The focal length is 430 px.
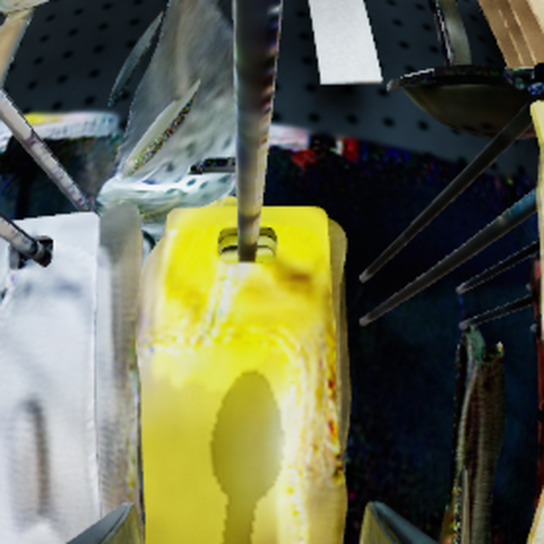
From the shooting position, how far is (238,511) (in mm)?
100

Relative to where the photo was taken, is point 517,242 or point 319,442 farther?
point 517,242

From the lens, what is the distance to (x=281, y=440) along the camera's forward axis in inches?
4.14

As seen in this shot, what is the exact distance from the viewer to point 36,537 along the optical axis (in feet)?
0.31

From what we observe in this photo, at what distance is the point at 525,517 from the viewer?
10.40 inches

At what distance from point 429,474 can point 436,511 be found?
31 millimetres

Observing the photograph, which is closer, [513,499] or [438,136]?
[513,499]

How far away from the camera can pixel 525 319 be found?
299 mm

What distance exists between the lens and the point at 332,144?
0.32 m

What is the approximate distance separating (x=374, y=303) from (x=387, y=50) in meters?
0.23

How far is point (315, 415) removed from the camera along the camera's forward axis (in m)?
0.11

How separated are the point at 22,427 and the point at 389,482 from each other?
0.25 metres

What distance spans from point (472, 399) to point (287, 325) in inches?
2.84

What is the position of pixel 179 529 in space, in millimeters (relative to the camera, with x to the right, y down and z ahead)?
(-24, 67, 97)

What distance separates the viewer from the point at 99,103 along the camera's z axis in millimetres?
322

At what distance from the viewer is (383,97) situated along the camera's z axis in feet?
1.10

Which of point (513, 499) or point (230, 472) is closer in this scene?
point (230, 472)

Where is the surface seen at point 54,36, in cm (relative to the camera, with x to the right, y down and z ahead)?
(-19.9, -23.5, 34.0)

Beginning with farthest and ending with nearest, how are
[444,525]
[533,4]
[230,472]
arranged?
[533,4], [444,525], [230,472]

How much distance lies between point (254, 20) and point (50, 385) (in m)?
0.10

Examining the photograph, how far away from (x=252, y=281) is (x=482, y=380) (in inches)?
3.40

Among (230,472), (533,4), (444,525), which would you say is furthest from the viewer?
(533,4)

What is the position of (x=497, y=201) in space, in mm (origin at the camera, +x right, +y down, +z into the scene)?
(183, -62, 320)
